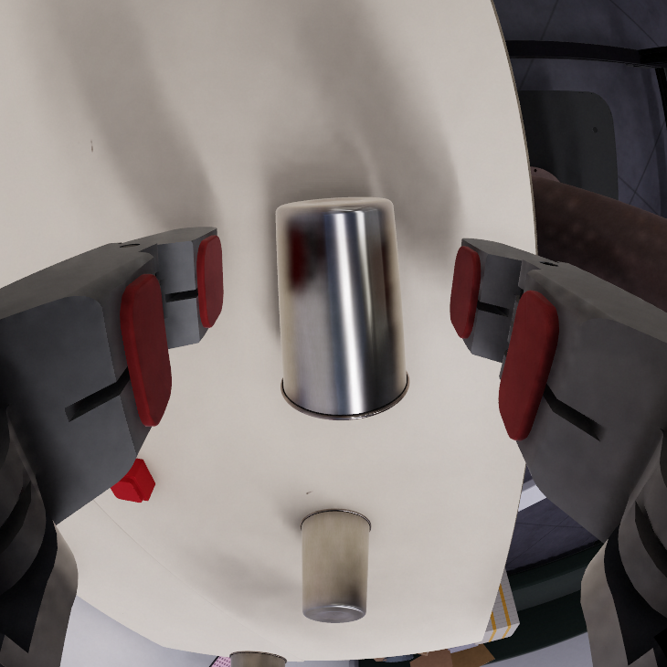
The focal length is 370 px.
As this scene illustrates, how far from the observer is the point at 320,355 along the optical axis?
0.141m

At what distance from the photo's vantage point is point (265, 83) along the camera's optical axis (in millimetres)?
136

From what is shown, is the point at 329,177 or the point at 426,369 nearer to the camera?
the point at 329,177

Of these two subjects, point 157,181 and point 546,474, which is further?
point 157,181

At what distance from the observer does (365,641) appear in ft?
1.653

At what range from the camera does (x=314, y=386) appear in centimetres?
14.7

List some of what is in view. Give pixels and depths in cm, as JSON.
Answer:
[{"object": "silver cup", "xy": [356, 348], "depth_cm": 13.8}]

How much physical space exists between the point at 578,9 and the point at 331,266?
3.884ft

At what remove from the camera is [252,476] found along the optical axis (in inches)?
10.13

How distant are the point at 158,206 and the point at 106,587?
0.646 m

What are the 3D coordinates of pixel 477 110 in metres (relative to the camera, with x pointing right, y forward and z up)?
(0.066, 0.140, 0.102)

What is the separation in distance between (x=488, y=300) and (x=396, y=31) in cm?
12.4

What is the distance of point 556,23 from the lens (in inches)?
24.17

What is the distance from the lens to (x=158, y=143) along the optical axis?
148mm

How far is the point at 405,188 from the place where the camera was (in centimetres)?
16.0

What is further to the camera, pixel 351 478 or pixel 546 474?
pixel 351 478

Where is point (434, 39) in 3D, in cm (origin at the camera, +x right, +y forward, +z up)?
(4.5, 12.4, 13.0)

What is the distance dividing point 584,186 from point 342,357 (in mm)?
770
